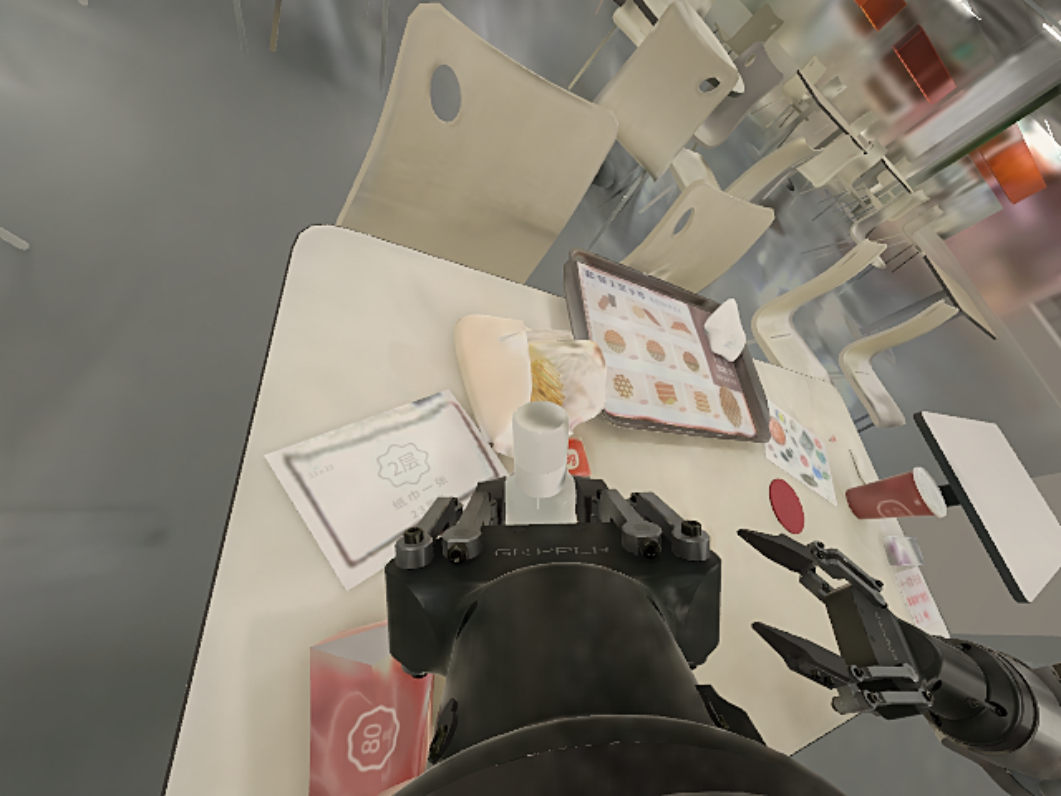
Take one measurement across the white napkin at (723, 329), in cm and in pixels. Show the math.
Real size ≈ 10.3 cm
Edges: (718, 308), (732, 361)
Apparent size = √((732 − 718)² + (361 − 308)²) = 55 px
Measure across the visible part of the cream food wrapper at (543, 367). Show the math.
Real size ≈ 16.4 cm
Edges: (467, 393), (601, 348)
Apparent size = √((601 − 467)² + (393 − 348)²) = 141 px
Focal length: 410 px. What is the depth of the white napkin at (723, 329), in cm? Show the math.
Distance from the camera = focal length × real size / apparent size = 410 × 10.3 / 55 = 76.8 cm
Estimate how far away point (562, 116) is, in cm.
64.0
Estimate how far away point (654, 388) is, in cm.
61.1
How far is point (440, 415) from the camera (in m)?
0.411
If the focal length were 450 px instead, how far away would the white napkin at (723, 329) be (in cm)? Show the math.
Distance from the camera = focal length × real size / apparent size = 450 × 10.3 / 55 = 84.3 cm
